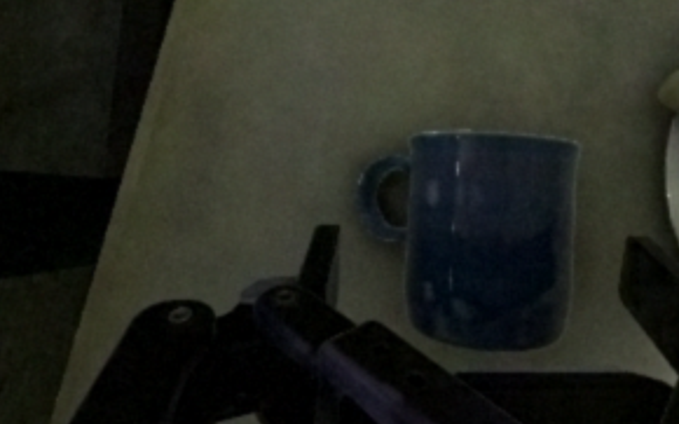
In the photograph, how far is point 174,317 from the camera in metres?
0.109

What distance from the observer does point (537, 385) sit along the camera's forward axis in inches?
3.55

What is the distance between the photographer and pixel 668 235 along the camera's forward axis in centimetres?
19.4

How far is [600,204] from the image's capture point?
20.0 centimetres

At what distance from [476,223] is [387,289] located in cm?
7.5

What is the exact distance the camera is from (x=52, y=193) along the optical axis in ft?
1.686

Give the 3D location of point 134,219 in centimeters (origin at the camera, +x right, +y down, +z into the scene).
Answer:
(-8.3, -0.1, 25.1)

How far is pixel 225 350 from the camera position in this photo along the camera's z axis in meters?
0.110

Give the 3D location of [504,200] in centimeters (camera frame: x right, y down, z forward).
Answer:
(5.2, -0.4, 15.3)

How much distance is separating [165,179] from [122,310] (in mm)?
56

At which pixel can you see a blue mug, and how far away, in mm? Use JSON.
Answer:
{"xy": [469, 272], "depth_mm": 157}

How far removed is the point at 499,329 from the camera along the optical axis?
0.156m

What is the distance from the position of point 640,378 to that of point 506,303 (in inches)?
2.55

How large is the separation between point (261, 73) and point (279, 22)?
2.5 centimetres

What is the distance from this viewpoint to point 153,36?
0.656 meters
